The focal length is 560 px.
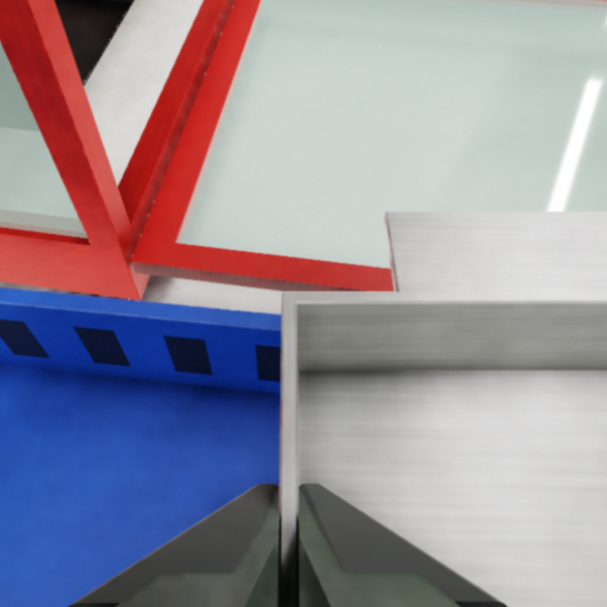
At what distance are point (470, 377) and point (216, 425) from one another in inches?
2.73

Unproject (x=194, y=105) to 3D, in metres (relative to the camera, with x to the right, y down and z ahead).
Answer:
(-0.035, -0.063, 0.176)

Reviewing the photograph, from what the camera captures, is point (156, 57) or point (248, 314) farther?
point (156, 57)

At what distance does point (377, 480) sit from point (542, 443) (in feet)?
0.079

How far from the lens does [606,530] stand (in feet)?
0.236

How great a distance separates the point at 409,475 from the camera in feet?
0.248

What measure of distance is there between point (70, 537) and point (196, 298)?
0.068 metres

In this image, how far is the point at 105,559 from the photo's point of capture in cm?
11.7

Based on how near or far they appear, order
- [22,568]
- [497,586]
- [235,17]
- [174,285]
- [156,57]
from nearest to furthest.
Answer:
[497,586]
[22,568]
[174,285]
[156,57]
[235,17]

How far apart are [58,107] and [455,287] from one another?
0.080 meters

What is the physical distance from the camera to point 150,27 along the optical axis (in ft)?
0.630

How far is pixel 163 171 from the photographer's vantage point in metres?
0.161

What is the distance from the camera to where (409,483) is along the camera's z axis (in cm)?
7.5

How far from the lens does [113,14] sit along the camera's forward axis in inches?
8.00

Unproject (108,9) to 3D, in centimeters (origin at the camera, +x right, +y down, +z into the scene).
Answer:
(-7.2, -10.9, 20.5)

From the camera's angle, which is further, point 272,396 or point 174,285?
point 174,285

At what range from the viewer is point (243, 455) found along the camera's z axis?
0.130 metres

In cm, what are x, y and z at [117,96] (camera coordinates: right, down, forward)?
(-5.7, -6.4, 17.1)

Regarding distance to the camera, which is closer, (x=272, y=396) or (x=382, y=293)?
(x=382, y=293)

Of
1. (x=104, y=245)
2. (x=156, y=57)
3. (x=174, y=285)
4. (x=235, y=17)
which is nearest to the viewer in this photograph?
(x=104, y=245)

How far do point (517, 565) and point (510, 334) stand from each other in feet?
0.096

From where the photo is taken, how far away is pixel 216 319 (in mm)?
115

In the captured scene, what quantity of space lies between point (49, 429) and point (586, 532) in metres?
0.113
